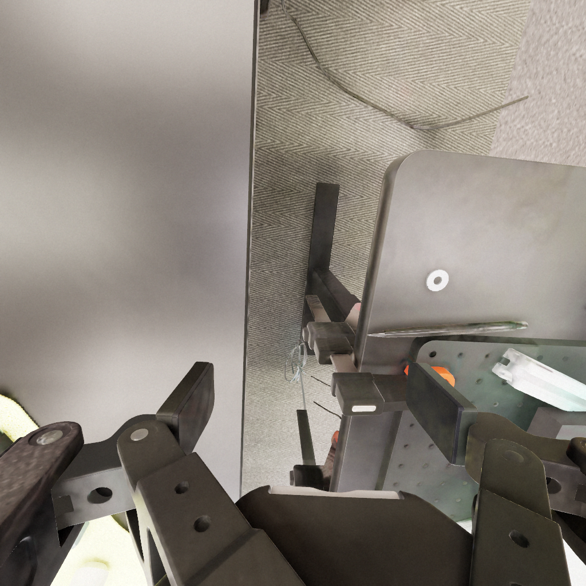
[request] Can you tell how far the spot at x=134, y=554 is from the camera?
[reply] 32.5 cm
[request] does the washer at x=429, y=285 sit further than 40 cm away from the lens
(yes/no)
[reply] no
[request] Compare the depth of the spot at x=88, y=428 and the pen at x=455, y=327; which is closer to the camera?
[reply] the pen at x=455, y=327
[request] I need to know if the spot at x=112, y=299 is closer than 10 cm to the camera. (yes/no)
[reply] no
[request] Estimate the depth separation of the spot at x=111, y=364 relative to the spot at x=99, y=146.
[reply] 5.4 cm
[request] Which one is deeper in the image, the spot at x=395, y=498 or the spot at x=155, y=185?
[reply] the spot at x=155, y=185
